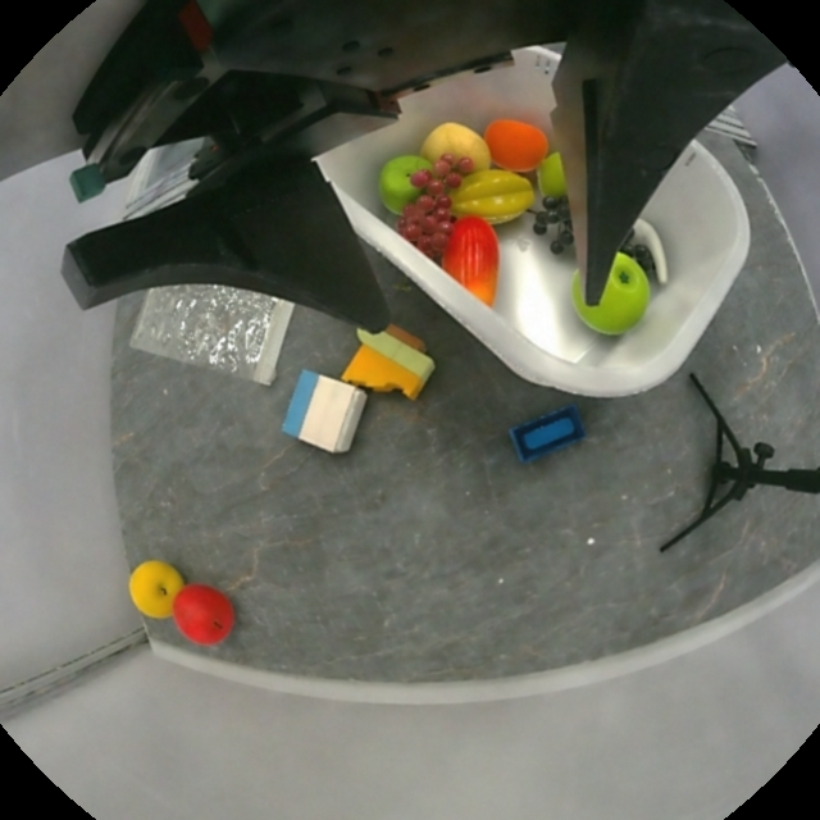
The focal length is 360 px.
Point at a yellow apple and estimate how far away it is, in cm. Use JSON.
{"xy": [156, 584], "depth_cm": 31.9}
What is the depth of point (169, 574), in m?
0.340
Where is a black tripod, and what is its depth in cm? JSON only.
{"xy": [805, 478], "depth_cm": 14.7}
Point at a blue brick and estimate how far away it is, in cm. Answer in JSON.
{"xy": [543, 442], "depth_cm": 29.9}
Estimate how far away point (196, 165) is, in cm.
40.7
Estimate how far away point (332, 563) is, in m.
0.344
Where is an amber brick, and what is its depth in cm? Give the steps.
Position in the image: (372, 364)
Opposite edges: (352, 361), (415, 398)
Span in pixels = √((415 - 352)² + (398 - 361)²) = 73 px
True span ≈ 7.0 cm
Depth = focal length · true span / span in pixels = 360 · 7.0 / 73 = 34.5 cm
